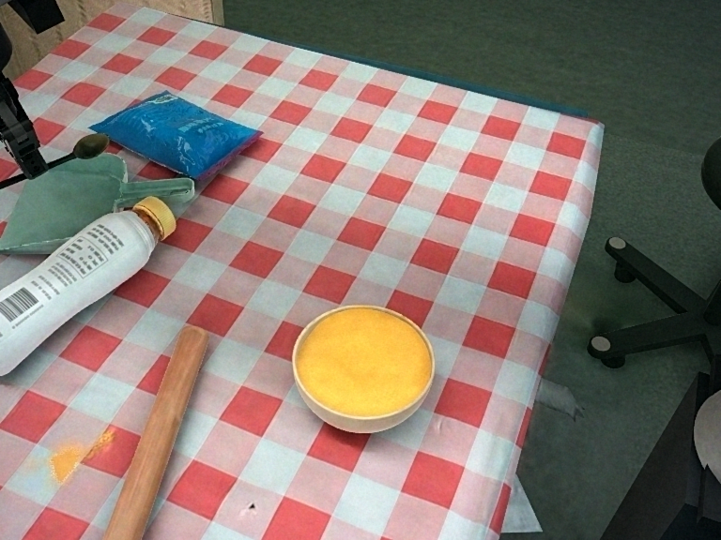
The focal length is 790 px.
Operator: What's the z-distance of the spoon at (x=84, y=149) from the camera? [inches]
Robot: Approximately 30.9 inches.
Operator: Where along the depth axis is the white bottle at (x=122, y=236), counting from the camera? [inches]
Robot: Approximately 28.3 inches.
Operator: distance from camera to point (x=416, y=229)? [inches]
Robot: Approximately 32.6 inches.
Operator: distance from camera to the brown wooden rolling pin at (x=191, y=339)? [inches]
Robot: Approximately 26.7 inches.
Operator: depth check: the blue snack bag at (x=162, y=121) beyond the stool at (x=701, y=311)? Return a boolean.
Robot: False
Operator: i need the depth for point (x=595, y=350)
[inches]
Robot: Approximately 62.9 inches.
